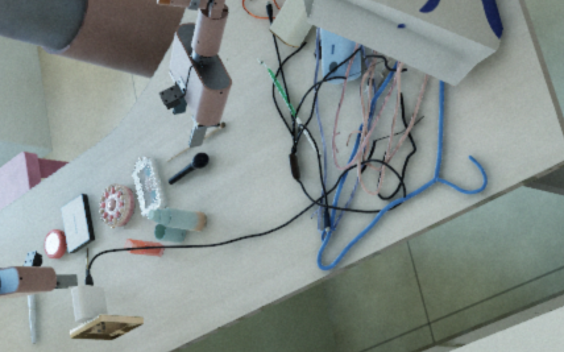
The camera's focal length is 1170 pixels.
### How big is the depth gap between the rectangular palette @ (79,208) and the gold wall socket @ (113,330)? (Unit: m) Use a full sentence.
Behind the gold wall socket @ (113,330), at a greater camera distance, sits the rectangular palette @ (79,208), by 0.4 metres.

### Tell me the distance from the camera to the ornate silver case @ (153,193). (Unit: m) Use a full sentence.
Seen from the camera, the ornate silver case @ (153,193) lies at a depth of 2.1 metres.

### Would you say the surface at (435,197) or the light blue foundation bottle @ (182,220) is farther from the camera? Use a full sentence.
Of the surface at (435,197) and the light blue foundation bottle @ (182,220), the more remote from the camera is the light blue foundation bottle @ (182,220).

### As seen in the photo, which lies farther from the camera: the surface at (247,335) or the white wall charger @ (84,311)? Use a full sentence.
In terms of distance to the camera, between the surface at (247,335) and the white wall charger @ (84,311) the larger belongs to the surface at (247,335).

